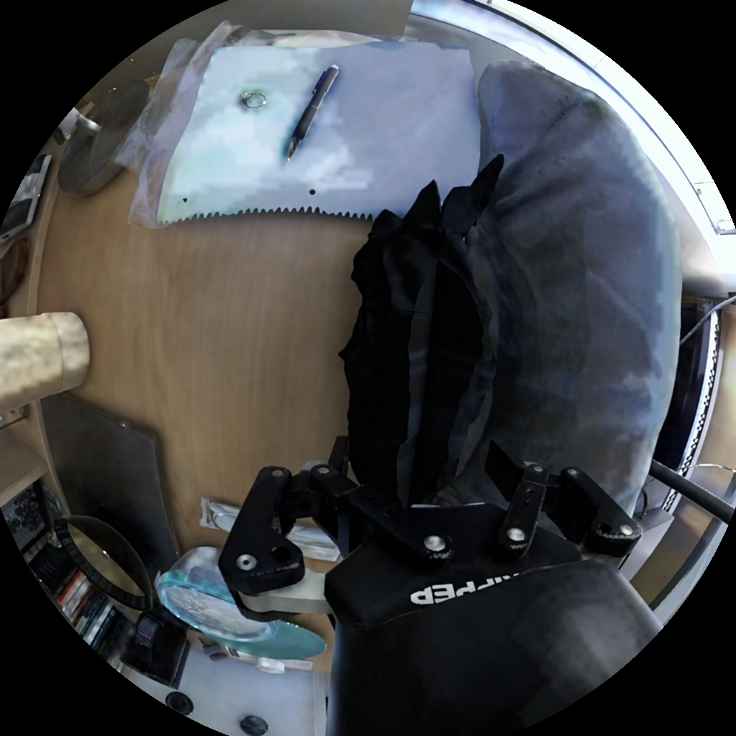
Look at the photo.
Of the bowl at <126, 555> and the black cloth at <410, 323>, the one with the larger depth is the bowl.
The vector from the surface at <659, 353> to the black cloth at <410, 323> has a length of 18.6 centimeters.
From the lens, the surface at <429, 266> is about 12.8 centimeters away.
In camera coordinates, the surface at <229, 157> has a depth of 16.3 centimeters.
